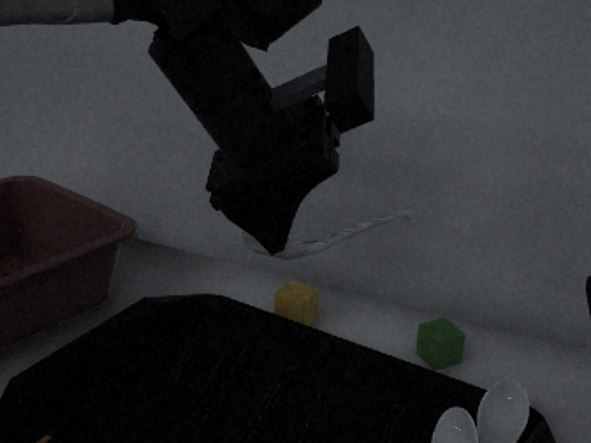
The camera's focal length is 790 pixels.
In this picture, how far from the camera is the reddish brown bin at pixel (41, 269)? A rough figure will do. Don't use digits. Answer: twenty-nine inches
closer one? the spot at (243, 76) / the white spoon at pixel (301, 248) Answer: the spot at (243, 76)
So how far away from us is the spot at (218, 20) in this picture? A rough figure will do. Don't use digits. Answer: twenty-one inches
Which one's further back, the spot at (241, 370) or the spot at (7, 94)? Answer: the spot at (7, 94)
